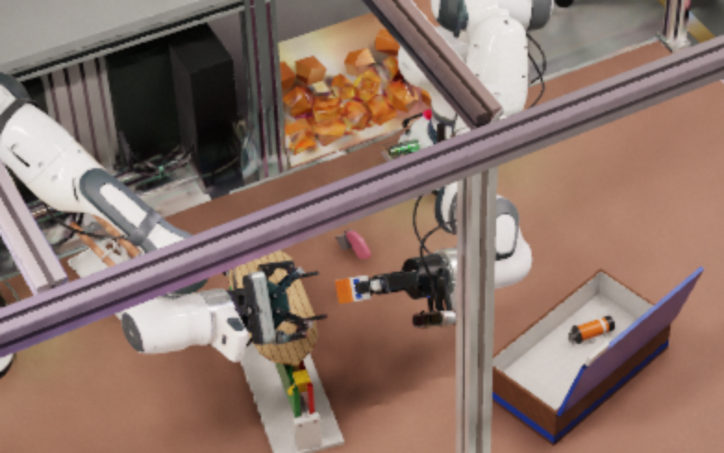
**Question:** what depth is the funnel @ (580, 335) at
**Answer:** 3.70 m.

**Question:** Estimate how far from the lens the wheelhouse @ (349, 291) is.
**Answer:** 3.40 m.

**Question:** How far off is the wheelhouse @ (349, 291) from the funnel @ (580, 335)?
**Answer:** 0.54 m.

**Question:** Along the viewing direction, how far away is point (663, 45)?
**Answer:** 4.38 m.

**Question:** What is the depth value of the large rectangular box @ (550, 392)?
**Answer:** 3.64 m.

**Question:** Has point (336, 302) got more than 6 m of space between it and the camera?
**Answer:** Nope.

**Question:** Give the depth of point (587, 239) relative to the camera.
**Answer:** 3.97 m.

